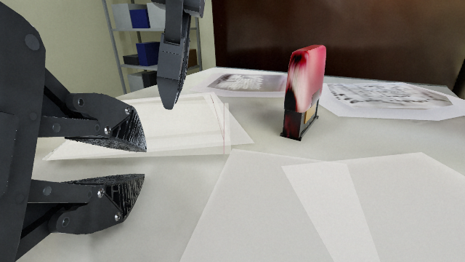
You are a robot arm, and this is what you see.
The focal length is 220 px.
Depth estimate for the flat bag at pixel 207,102, please. I need it in mm. Answer: 346
Depth estimate for the red stamp at pixel 303,59, please. I need it in mm. Answer: 211
Depth estimate for the spot at pixel 314,121, please. I need it in mm. Answer: 286
Depth estimate for the spot at pixel 172,1, please. I need it in mm. Answer: 238
Depth estimate for the spot at pixel 290,148, please. I need it in mm. Answer: 232
Relative to my gripper, is the red stamp at pixel 303,59 on the left or the right? Answer: right
how much to move the arm left or right and up or down so it lines up with the flat bag at pixel 207,102
I need it in mm. Use signs: + is right and up. Answer: (+33, +95)
State the lateral offset of the spot at pixel 172,1 with respect to the gripper tips. I need it in mm. Use signs: + is right. Answer: +15
